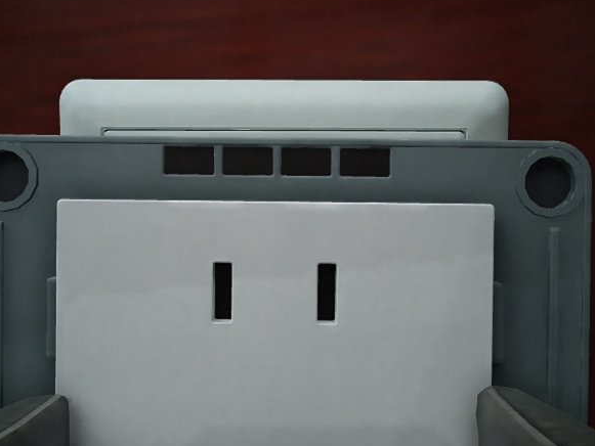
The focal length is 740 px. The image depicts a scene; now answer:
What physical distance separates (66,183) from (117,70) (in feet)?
0.304

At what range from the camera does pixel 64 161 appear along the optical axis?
3.79 inches

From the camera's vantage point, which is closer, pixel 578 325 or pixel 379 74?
pixel 578 325

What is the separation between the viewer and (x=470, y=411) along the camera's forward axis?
0.301ft

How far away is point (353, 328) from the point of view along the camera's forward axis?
0.091m

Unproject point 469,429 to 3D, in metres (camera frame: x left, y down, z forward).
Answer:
(-0.021, 0.025, 0.092)

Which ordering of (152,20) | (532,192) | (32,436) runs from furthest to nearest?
(152,20) > (532,192) > (32,436)

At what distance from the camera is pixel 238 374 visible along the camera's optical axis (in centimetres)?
9.1

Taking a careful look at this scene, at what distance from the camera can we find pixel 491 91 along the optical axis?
0.142m

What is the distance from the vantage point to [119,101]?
14.0 cm

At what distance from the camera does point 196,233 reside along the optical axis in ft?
0.299

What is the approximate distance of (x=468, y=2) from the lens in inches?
7.15

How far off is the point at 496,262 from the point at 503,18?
0.342 ft

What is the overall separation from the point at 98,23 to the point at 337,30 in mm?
58

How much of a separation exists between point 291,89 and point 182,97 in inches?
0.81

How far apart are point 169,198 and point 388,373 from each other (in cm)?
3.6

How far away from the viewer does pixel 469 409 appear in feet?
0.301

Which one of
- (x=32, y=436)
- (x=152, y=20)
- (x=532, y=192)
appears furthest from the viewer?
(x=152, y=20)

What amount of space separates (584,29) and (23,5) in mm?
137

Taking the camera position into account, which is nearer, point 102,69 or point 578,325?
point 578,325

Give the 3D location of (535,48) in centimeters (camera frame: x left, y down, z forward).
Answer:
(-5.8, -4.3, 18.3)

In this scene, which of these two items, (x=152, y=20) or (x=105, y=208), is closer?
(x=105, y=208)

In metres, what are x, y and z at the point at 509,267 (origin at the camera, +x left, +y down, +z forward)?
(-0.028, 0.006, 0.097)
